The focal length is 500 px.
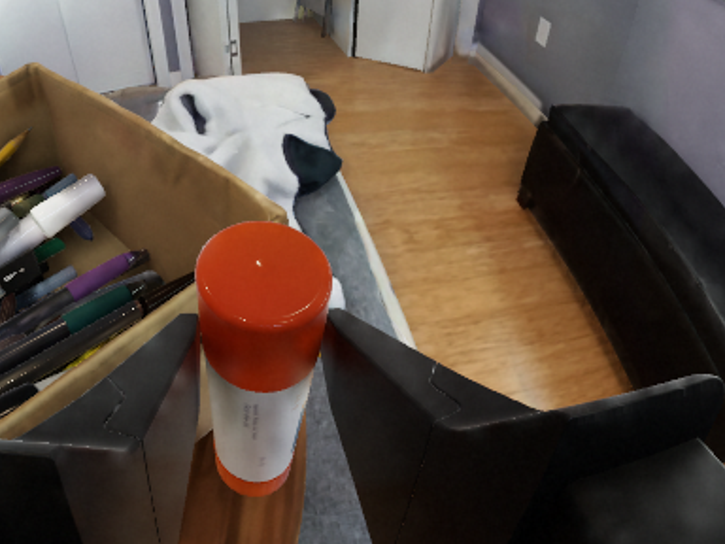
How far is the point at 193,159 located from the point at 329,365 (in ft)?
0.373

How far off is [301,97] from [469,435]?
4.309ft

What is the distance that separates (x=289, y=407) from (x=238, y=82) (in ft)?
4.153

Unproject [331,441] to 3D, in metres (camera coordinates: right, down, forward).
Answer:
(-0.037, 0.247, 0.711)

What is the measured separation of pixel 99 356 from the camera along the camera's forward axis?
4.65 inches

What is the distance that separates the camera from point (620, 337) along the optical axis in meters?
1.425

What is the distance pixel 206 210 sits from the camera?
7.70 inches

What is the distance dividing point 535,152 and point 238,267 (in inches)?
69.49

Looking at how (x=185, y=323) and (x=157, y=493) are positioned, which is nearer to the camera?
(x=157, y=493)

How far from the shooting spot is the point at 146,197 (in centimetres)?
22.6

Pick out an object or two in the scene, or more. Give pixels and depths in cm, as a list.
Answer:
- glue stick (248, 463): 13.1 cm

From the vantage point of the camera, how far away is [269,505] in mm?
200

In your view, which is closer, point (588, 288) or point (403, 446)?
point (403, 446)

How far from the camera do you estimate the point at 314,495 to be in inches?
26.33

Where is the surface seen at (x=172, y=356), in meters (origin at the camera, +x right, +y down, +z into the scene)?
(-0.031, 0.014, 0.077)

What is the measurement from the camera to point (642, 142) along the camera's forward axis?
1.493 m

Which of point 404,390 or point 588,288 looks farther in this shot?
point 588,288

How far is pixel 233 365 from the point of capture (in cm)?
9.2
